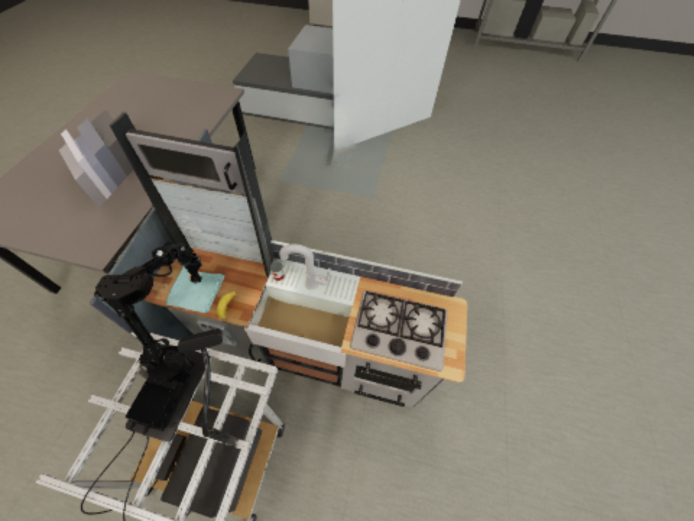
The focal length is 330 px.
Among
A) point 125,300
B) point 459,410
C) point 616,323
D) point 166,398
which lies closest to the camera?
point 125,300

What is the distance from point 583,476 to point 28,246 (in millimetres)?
2308

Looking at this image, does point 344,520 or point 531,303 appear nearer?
point 344,520

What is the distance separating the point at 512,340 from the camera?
1638 millimetres

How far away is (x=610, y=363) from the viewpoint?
5.232ft

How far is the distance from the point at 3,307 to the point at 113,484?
128.1 cm

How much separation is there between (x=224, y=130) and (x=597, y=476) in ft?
9.568

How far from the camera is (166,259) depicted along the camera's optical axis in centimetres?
86.2

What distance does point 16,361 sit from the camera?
1.472 meters

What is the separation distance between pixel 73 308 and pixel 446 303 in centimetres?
181.0

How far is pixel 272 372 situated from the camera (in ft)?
3.236

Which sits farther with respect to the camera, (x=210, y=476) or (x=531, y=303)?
(x=531, y=303)

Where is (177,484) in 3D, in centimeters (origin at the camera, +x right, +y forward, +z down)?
(-48.1, 90.6, 62.8)

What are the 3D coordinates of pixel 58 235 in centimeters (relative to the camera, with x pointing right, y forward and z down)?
(-110.3, 121.1, -9.6)

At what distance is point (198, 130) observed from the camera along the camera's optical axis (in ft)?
5.238

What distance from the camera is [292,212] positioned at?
2.052 m

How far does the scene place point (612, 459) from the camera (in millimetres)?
1371
